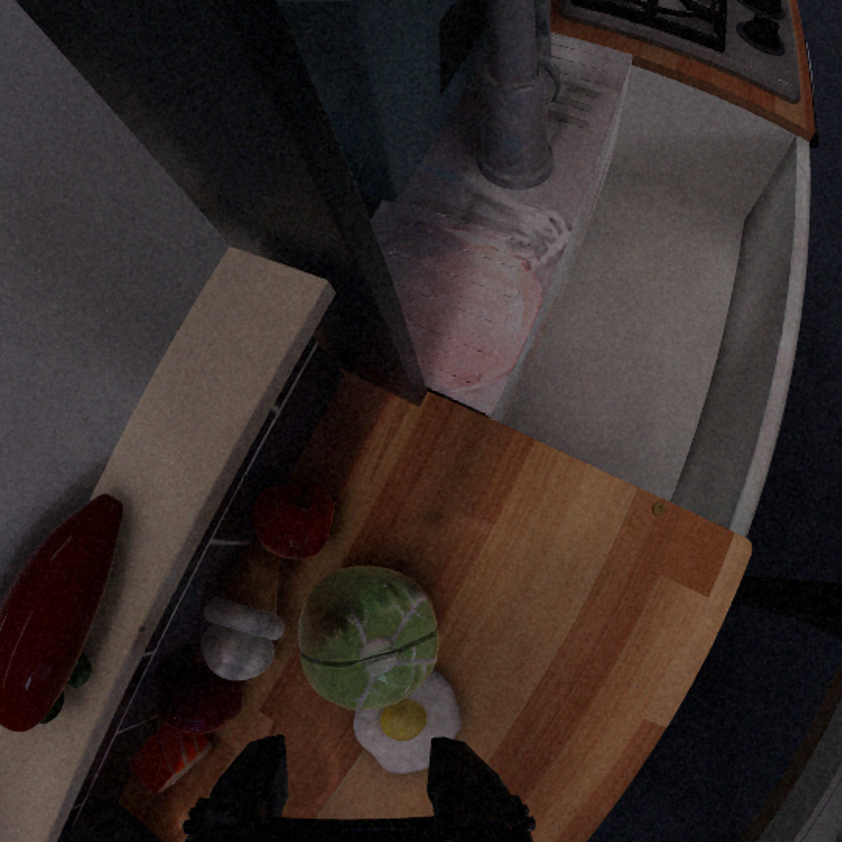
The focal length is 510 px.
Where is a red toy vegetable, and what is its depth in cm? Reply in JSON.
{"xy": [288, 519], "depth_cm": 22.7}
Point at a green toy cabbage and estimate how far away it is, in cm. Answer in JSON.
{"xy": [397, 679], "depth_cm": 18.0}
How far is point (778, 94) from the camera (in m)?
0.245
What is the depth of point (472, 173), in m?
0.294
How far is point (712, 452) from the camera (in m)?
0.286
